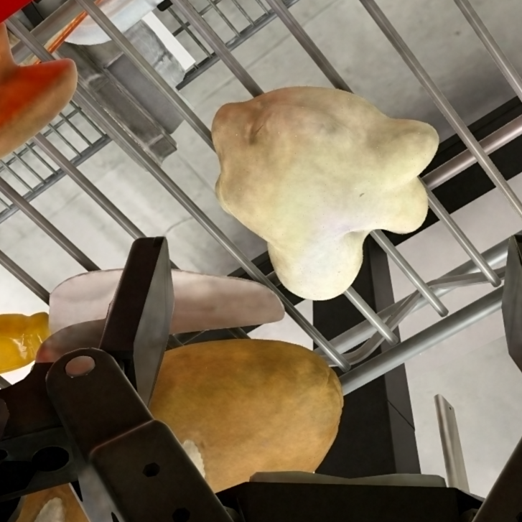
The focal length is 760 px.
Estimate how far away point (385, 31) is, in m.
0.205
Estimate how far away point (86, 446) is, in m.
0.117
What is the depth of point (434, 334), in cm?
24.7
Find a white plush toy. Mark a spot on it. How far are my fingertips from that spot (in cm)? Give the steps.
Where the fingertips would meet: at (338, 245), depth ~ 18.4 cm
White plush toy: at (342, 182), depth ~ 19.0 cm
Ahead = object depth - fingertip depth = 19.0 - 18.4 = 0.6 cm
Right of the fingertips ~ 0.1 cm
Down from the fingertips ~ -1.5 cm
Distance = sqrt(ahead**2 + right**2 + down**2) = sqrt(0.6**2 + 0.1**2 + (-1.5)**2) = 1.6 cm
